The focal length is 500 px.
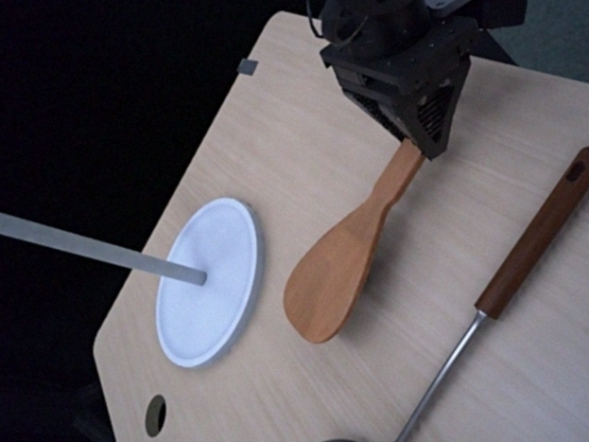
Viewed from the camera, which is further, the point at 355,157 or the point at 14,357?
the point at 14,357

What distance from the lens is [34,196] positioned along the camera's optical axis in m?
1.541

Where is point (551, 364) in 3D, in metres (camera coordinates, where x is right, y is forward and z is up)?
(0.157, 0.308, -0.088)

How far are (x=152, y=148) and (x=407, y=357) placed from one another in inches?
56.20

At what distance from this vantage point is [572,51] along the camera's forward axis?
1033 mm

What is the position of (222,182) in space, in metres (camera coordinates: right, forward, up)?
(-0.096, 0.673, 0.052)

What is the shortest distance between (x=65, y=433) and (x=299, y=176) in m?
1.288

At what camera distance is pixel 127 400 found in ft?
2.211

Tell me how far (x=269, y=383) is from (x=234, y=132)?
353 millimetres

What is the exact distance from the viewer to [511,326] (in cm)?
33.3

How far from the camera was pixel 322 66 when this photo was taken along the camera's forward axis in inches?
23.12

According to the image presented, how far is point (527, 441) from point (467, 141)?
0.726ft

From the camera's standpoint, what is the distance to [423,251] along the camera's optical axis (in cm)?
40.3

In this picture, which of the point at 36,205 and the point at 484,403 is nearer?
the point at 484,403

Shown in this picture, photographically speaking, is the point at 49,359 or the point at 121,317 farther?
the point at 49,359

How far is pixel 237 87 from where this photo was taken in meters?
0.728

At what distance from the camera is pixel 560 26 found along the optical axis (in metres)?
1.072
